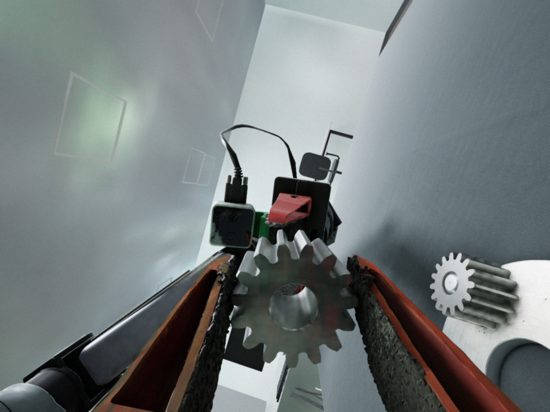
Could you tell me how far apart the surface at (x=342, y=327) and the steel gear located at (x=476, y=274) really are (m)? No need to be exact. 0.12 meters.
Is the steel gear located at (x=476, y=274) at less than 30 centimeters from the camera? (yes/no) Yes.
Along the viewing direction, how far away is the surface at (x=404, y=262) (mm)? 294 millimeters.
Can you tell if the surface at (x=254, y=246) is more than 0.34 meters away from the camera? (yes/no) Yes.
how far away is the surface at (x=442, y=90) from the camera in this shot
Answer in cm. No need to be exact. 33 centimeters.
